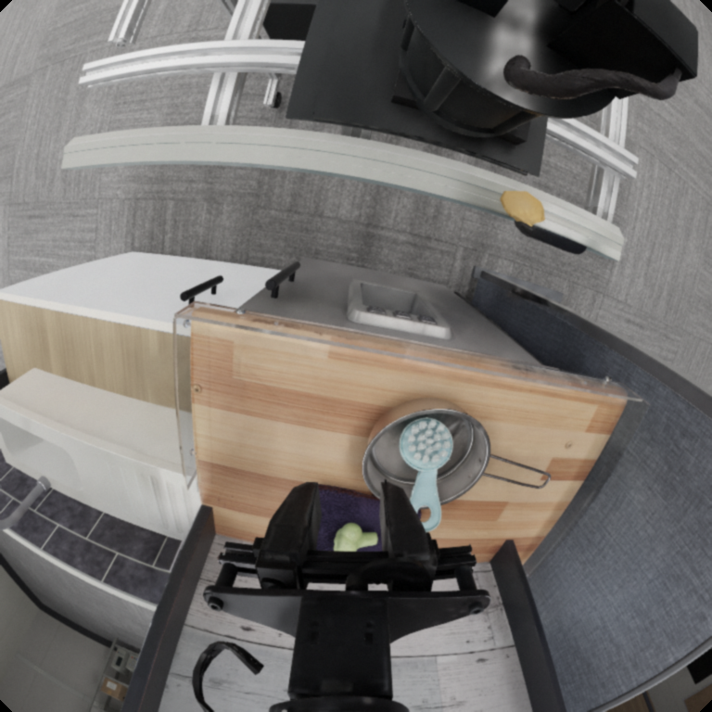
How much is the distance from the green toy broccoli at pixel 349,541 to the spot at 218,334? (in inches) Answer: 8.3
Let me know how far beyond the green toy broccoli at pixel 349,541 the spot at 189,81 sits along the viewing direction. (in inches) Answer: 12.8
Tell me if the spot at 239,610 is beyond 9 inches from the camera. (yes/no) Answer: no
